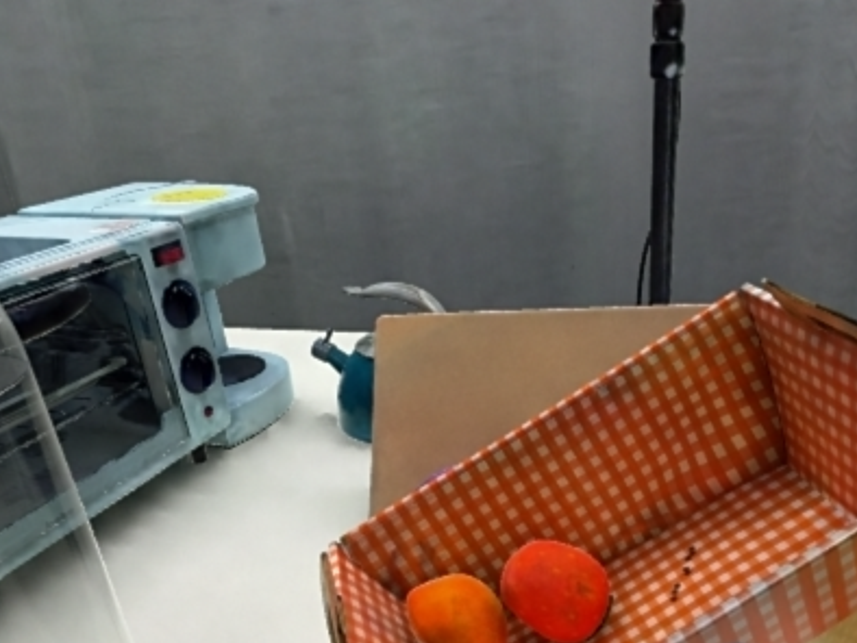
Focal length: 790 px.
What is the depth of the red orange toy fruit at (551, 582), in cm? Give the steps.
Actual span ≈ 5.5 cm
Opposite edges: (518, 549), (598, 629)
Span in the image = √((598 - 518)² + (629 - 549)²) = 113 px
Distance from the camera = focal length × actual span / span in the image = 790 × 5.5 / 113 = 38.5 cm
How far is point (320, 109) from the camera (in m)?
1.278
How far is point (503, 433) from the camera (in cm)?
54.3
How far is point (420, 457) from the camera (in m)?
0.545
